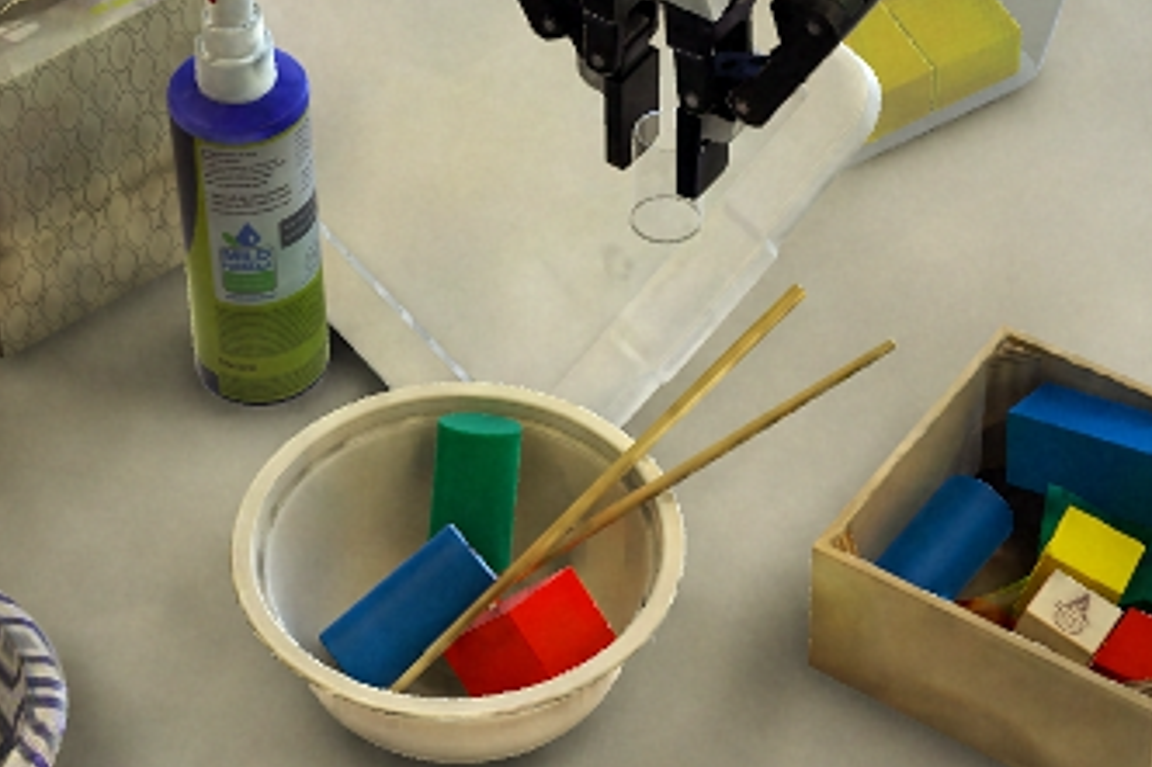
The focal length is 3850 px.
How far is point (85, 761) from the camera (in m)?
1.308
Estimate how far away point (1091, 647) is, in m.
1.268
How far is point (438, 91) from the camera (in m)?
1.472
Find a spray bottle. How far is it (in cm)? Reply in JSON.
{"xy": [251, 251], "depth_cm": 137.6}
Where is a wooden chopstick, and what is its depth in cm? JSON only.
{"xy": [844, 373], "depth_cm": 128.6}
